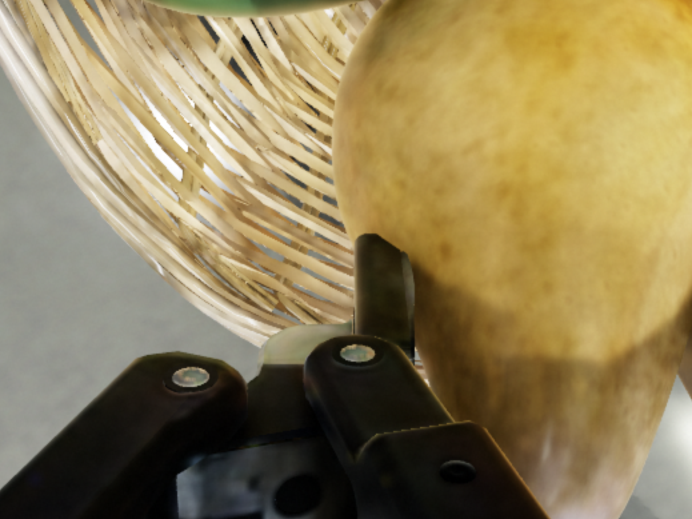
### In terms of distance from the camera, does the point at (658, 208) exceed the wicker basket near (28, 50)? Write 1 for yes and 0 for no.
0

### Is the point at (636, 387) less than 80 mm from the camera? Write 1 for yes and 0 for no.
0

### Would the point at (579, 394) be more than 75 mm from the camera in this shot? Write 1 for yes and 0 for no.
1

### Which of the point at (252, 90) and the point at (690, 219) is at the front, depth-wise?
point at (690, 219)

